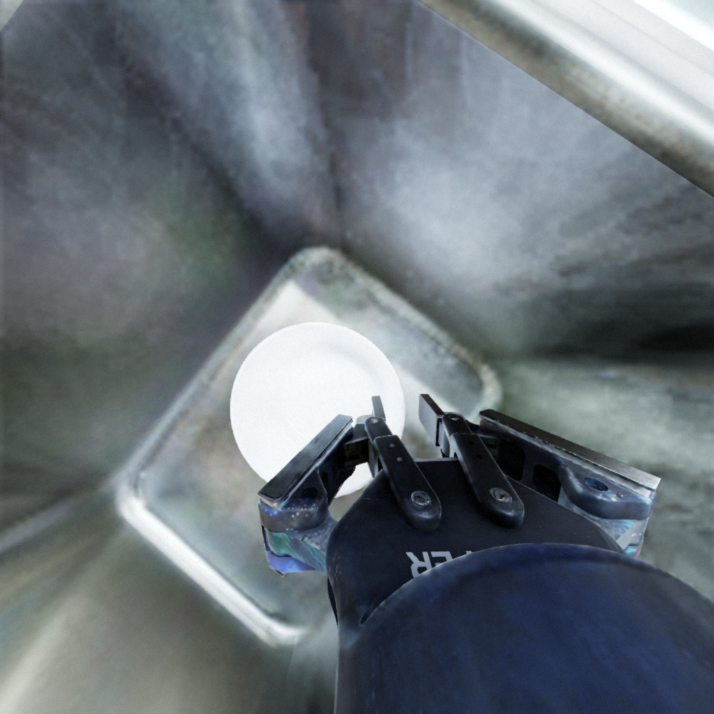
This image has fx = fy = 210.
Q1. Which object lies further away from the lens, point x=252, y=91 or point x=296, y=450?
A1. Point x=296, y=450.

Q2. Which object lies further away from the lens, point x=84, y=713 or point x=576, y=191?
A2. Point x=84, y=713.

Q3. How far is point x=153, y=385 from where the picture was taken, in millimetres?
A3. Around 184 mm.

Q4. How much distance separates the camera from point x=359, y=304, in millimetres?
A4. Around 231 mm.

Q5. How far do you reckon point x=359, y=304 is from point x=252, y=91, in millimetres?
A5. Around 157 mm.

